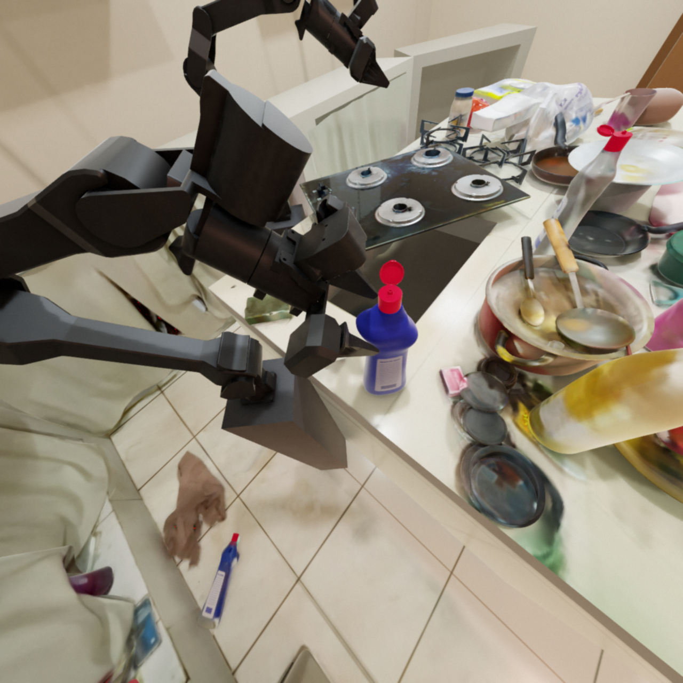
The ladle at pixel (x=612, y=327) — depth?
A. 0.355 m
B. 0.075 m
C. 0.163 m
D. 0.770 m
A
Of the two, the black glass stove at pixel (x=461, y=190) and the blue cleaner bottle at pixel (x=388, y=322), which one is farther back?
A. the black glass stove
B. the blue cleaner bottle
A
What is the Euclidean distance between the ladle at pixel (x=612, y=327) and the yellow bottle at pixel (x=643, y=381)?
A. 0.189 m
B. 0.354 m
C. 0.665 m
A
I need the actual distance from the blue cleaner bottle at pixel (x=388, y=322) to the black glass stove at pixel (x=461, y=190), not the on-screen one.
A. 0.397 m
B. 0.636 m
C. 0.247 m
B
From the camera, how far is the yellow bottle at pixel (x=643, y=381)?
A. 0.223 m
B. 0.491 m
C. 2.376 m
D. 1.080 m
A
